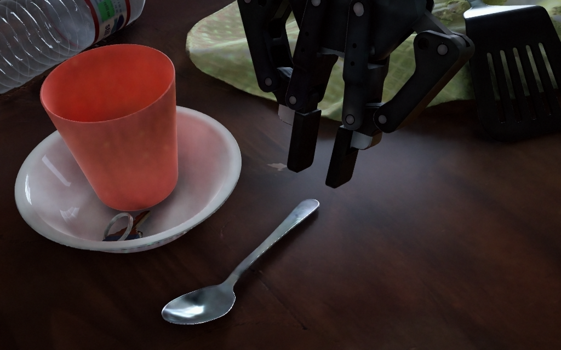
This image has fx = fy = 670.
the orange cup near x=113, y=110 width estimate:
7.0 cm
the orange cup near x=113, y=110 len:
10.1 cm
